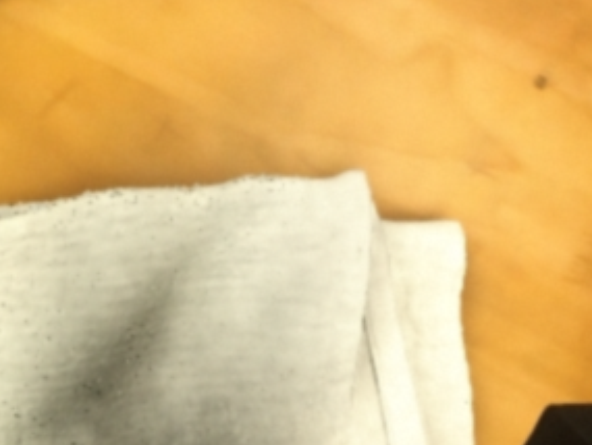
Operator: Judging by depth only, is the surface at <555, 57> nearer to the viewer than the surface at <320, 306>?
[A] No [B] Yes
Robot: [A]
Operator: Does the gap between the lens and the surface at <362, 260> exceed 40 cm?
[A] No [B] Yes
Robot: [A]
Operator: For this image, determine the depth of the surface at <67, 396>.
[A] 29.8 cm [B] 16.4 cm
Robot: [B]
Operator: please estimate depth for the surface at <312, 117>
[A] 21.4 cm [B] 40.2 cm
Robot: [A]
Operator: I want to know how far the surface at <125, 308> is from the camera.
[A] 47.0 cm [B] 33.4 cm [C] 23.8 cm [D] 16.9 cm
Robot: [D]
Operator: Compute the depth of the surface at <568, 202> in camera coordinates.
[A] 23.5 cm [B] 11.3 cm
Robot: [A]
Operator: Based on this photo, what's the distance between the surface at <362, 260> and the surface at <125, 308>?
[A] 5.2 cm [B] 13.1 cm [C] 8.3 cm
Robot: [C]
